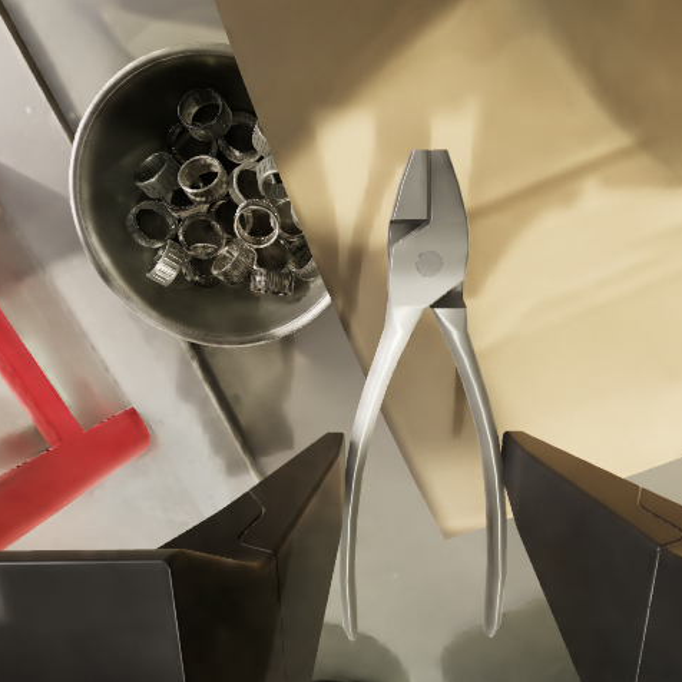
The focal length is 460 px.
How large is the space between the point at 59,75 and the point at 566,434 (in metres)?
0.45

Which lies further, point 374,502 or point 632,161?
point 374,502

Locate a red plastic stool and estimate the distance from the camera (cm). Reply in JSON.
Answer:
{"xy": [27, 500], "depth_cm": 34.2}

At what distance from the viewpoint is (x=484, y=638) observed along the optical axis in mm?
514

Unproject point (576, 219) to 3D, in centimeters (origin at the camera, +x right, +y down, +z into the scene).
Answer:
(7.0, -3.6, 12.9)

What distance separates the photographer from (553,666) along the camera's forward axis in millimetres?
519

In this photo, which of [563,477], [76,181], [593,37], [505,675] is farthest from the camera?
[505,675]

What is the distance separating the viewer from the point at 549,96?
12.1cm

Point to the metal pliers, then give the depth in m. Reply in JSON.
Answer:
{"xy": [442, 252], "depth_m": 0.088}

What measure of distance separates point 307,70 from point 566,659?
25.42 inches

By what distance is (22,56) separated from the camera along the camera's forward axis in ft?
1.23

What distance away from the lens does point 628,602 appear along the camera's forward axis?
0.06 meters

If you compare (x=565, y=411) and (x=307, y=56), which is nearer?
(x=307, y=56)

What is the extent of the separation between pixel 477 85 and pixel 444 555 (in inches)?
18.78

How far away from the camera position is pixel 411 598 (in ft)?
1.66

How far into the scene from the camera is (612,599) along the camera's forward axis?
0.205 feet

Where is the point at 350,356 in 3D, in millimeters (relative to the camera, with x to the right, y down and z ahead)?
(11, 14, 434)

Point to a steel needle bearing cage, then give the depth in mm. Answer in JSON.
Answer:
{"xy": [166, 207], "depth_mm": 381}

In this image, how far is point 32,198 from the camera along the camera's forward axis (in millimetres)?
404

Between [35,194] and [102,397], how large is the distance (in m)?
0.18
